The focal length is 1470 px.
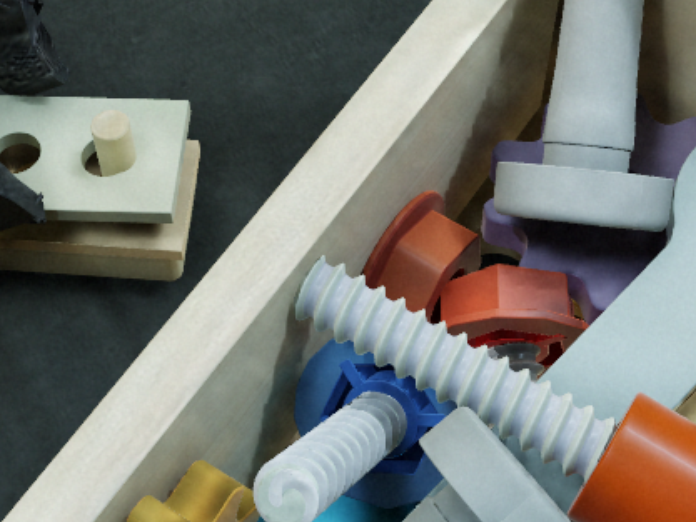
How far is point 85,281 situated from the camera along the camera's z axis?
1.067 feet

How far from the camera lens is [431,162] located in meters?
0.280

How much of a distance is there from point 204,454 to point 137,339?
2.90 inches

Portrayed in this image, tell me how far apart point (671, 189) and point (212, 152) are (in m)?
0.118

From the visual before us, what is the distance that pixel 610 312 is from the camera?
0.865 feet

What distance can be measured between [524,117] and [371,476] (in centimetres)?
9.7

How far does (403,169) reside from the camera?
0.876 feet

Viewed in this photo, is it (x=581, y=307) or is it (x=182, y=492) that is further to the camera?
(x=581, y=307)

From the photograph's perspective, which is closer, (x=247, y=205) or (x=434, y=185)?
(x=434, y=185)

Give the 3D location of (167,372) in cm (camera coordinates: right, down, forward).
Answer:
(-2.9, 1.8, 23.2)

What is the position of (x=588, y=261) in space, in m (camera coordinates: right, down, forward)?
(0.046, 0.000, 0.285)

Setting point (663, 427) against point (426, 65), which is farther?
point (426, 65)

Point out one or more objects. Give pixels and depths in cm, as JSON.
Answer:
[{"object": "grey toy", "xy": [576, 105], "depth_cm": 26.7}]

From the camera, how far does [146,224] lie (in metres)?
0.315

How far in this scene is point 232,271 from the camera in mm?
242

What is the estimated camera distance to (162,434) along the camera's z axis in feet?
0.744

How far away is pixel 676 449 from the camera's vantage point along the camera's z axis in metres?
0.231

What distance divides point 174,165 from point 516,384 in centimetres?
10.2
